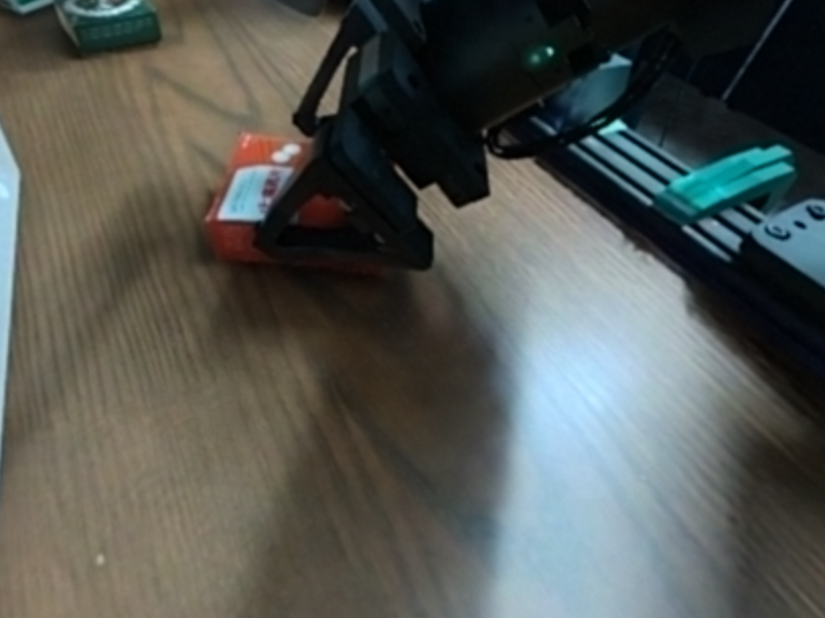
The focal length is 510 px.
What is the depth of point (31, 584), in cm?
16.0
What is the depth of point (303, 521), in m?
0.178
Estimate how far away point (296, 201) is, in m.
0.197
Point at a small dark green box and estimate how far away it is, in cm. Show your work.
Position in the image: (132, 11)
Opposite edges: (63, 26), (157, 10)
Apparent span = √((157 - 63)² + (26 - 10)²) = 95 px
Real span ≈ 7.3 cm
Depth = focal length × real span / apparent span = 510 × 7.3 / 95 = 39.2 cm
